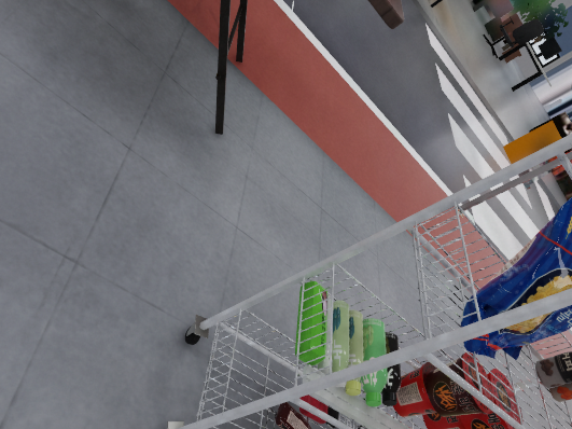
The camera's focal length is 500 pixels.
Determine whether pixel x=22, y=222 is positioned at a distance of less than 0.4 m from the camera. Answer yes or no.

no

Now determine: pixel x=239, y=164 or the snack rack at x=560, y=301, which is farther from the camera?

pixel x=239, y=164

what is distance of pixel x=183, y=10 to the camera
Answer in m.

1.89 m

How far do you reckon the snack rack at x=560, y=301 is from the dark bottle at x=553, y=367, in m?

0.56 m

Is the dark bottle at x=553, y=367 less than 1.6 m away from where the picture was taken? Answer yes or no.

yes

